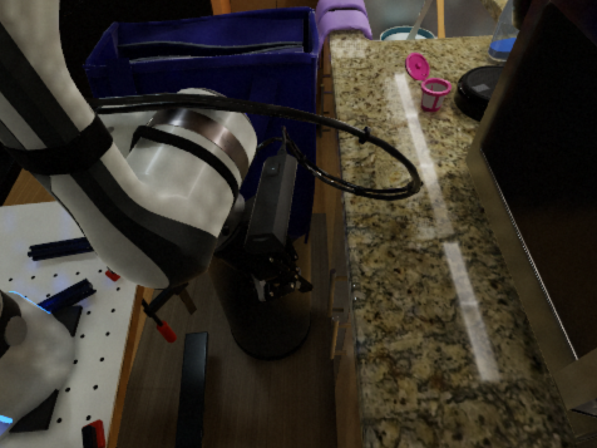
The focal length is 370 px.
Depth reading at the pink reusable coffee pod located at x=414, y=63?
=> 68.3 cm
What's the as-the-crow-flies distance from the spot at x=114, y=229 to the pink reusable coffee pod located at x=414, y=63?
=> 62.6 cm
Tell me the distance between the spot at x=547, y=308 and the spot at x=438, y=343.
=> 11.2 cm
Determine whether the spot at x=176, y=99 is positioned at a distance of less than 58 cm from the camera.
=> yep
From where this photo was taken, how far away is the spot at x=114, y=229?
=> 23.8 cm
Determine whether the spot at x=28, y=221 is positioned farther from the camera than the spot at x=438, y=343.
=> yep
Depth estimate for the spot at x=401, y=146, please.
=> 64.4 cm
If I drew a straight line from the spot at x=401, y=146 to the spot at x=299, y=426, how long would it be?
=> 97.3 cm
